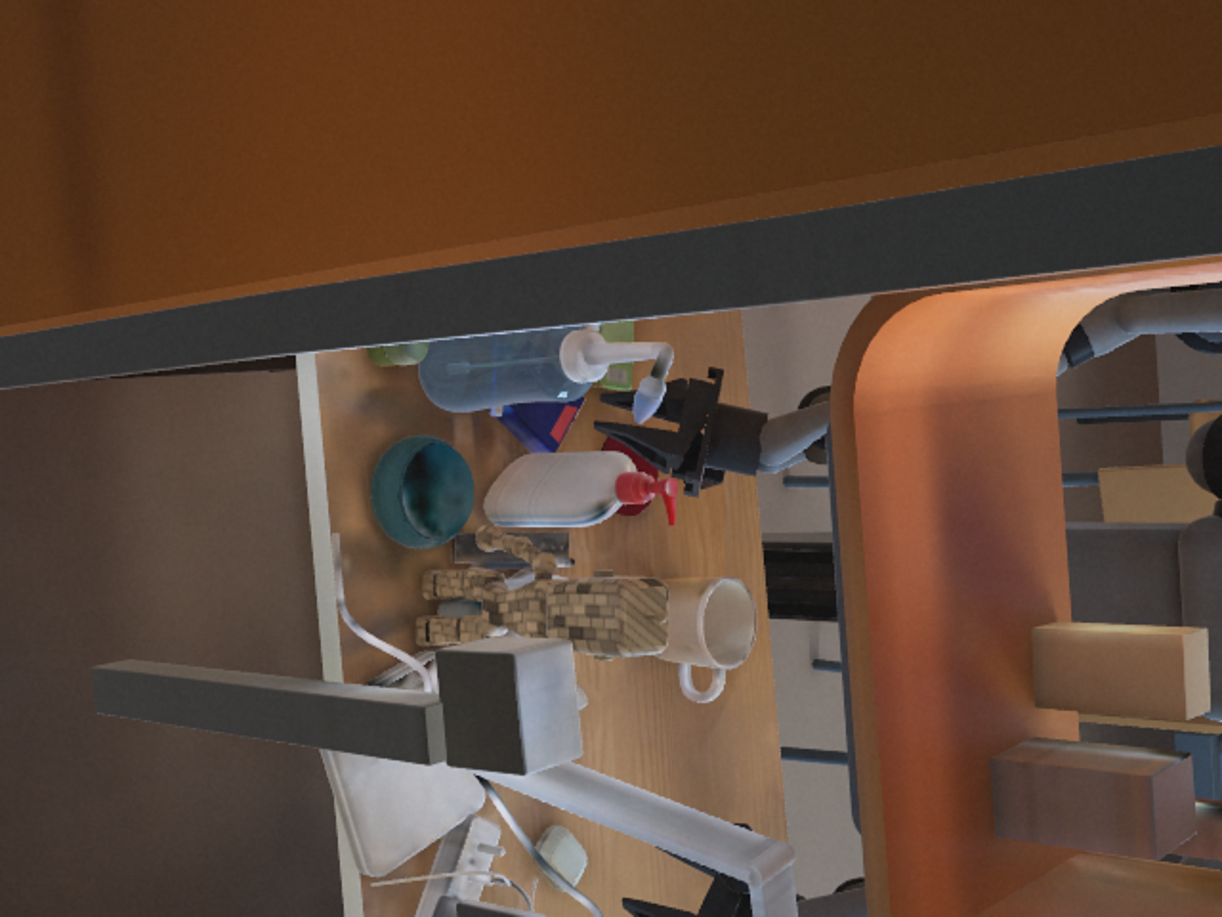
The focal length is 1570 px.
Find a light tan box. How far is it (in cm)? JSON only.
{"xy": [1129, 665], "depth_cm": 98.7}
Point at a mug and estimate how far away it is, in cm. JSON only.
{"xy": [695, 633], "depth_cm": 145.1}
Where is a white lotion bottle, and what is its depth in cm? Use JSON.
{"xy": [550, 497], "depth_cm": 130.1}
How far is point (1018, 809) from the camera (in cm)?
97.5
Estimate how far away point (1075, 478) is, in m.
2.525
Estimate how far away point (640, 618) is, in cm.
114.8
